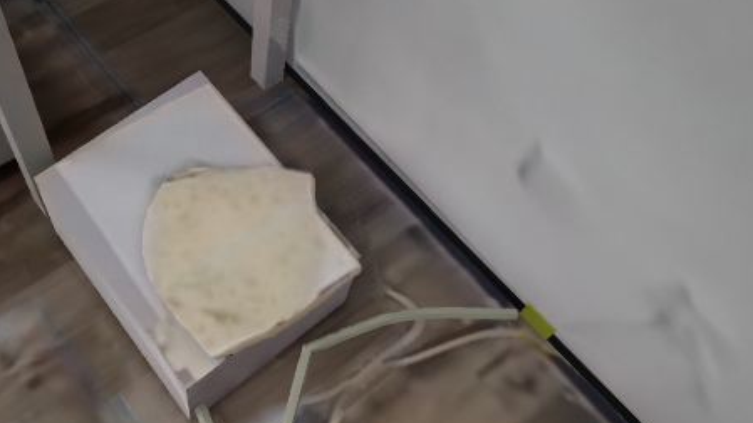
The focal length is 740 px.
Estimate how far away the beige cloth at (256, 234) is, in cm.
115.1
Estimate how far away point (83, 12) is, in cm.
165.1
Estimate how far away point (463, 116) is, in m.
1.196
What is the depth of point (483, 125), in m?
1.166
